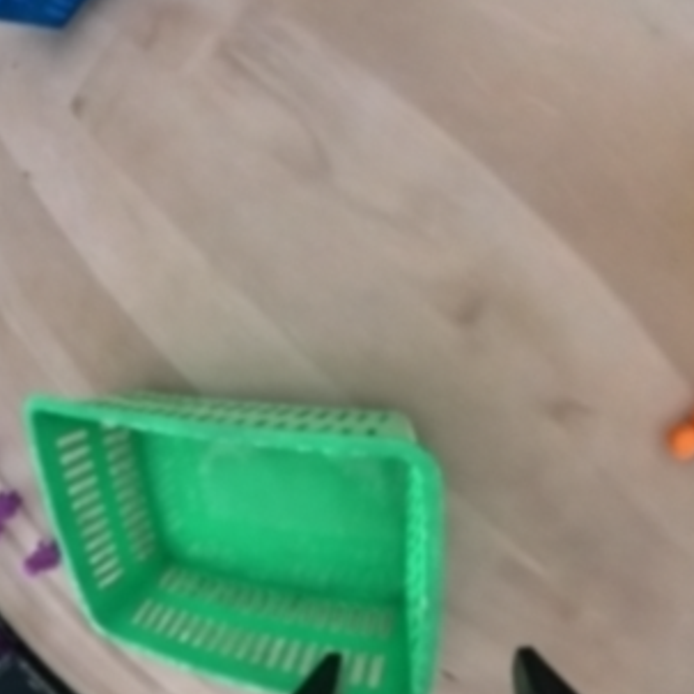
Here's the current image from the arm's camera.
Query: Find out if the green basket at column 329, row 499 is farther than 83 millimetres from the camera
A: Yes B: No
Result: A: Yes
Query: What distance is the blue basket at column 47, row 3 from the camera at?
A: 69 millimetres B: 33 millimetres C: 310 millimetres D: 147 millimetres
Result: D: 147 millimetres
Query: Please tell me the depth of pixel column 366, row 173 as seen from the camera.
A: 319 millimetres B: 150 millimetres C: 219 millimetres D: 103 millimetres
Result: B: 150 millimetres
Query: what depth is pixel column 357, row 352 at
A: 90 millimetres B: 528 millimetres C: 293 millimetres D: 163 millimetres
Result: D: 163 millimetres
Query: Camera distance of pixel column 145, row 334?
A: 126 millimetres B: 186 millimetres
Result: B: 186 millimetres
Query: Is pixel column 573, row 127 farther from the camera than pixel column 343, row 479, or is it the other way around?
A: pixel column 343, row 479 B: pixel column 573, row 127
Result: A: pixel column 343, row 479
